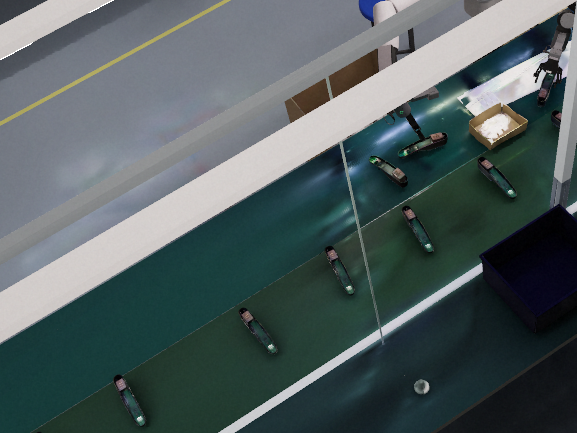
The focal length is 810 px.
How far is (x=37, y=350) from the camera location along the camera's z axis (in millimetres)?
3027

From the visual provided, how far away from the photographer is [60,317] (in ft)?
10.142

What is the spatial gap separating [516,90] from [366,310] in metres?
1.152

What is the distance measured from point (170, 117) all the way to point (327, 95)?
3.299 ft

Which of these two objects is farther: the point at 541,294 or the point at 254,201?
the point at 254,201

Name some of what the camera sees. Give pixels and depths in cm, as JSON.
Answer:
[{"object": "dark tote", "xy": [548, 287], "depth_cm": 277.9}, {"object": "open brown cardboard box", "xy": [512, 131], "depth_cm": 312.5}, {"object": "large white sheet", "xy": [524, 65], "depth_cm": 336.2}]

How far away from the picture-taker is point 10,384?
2.966m

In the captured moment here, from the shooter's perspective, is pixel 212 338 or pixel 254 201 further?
pixel 254 201

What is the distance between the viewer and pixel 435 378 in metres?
2.674

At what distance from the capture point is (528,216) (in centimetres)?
296.1

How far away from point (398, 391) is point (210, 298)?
0.785 metres

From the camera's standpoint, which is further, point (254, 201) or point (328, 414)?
point (254, 201)

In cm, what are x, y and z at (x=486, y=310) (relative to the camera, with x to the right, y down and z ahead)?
(68.0, 32.3, 277.7)

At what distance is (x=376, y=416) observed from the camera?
8.659ft

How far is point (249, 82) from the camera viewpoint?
468.3 centimetres

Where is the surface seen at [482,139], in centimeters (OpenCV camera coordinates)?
(75.6, -30.0, 315.0)

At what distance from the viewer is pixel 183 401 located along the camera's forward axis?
2804 mm

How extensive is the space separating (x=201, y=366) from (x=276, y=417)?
344 mm
